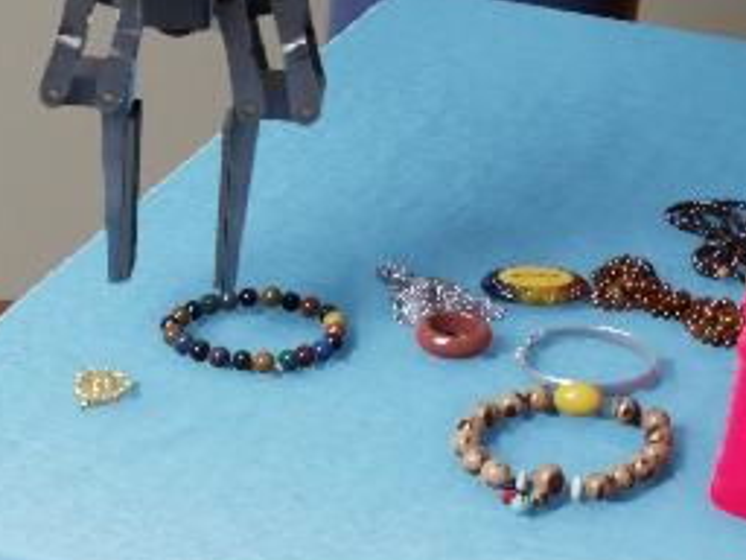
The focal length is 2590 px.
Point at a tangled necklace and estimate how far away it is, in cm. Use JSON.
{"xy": [423, 301], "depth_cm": 98.6}
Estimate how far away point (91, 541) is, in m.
0.840
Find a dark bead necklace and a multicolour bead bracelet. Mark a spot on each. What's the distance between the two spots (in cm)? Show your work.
Dark bead necklace: at (724, 240), depth ≈ 103.1 cm
Multicolour bead bracelet: at (187, 348), depth ≈ 94.9 cm
Offset in the image plane ≈ 22.4 cm
Depth offset = 103.1 - 94.9 = 8.2 cm
Distance = √(offset in the image plane² + depth offset²) = √(22.4² + 8.2²) = 23.9 cm
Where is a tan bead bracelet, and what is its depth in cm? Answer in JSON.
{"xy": [496, 471], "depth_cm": 86.5}
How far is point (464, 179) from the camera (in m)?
1.098
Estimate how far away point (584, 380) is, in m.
0.941
